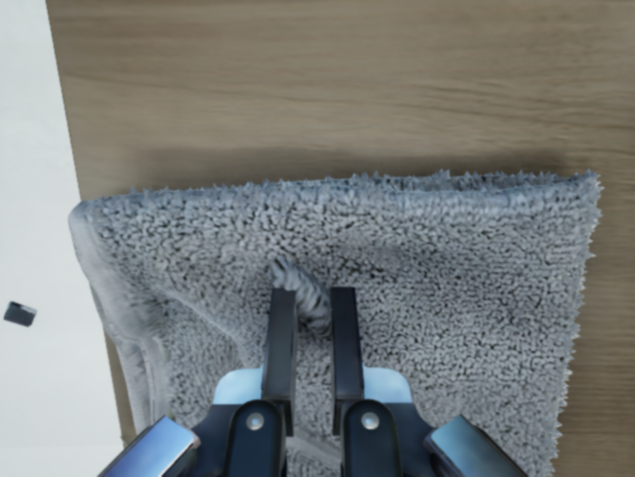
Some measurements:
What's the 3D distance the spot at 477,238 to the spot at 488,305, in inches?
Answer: I'd say 1.2 inches.
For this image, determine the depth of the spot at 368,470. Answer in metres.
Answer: It's 0.083 metres away.
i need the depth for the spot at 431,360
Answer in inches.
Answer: The spot at 431,360 sits about 5.8 inches away.
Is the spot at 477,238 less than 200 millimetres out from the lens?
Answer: Yep
